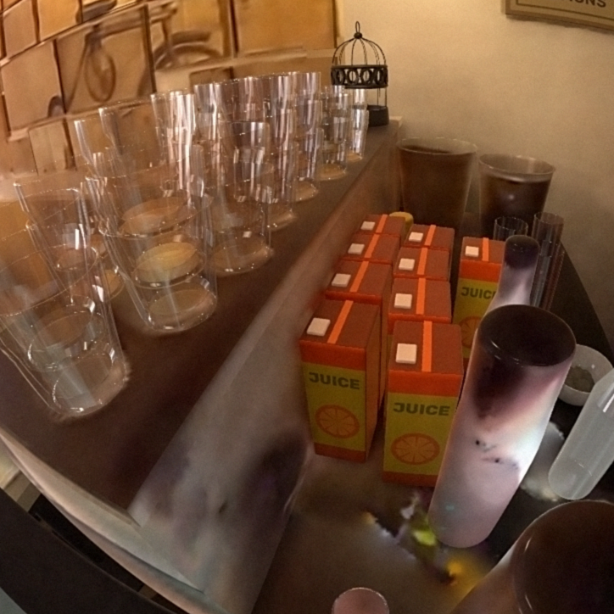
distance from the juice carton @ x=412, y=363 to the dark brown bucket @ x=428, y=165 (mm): 665
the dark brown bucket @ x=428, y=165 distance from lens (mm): 863
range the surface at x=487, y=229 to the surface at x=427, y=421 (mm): 673
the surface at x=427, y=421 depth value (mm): 375
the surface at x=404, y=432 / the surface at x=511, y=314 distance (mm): 188
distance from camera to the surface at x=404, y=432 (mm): 392
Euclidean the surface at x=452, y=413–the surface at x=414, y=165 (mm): 695
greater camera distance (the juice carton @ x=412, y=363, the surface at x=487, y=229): surface at x=487, y=229
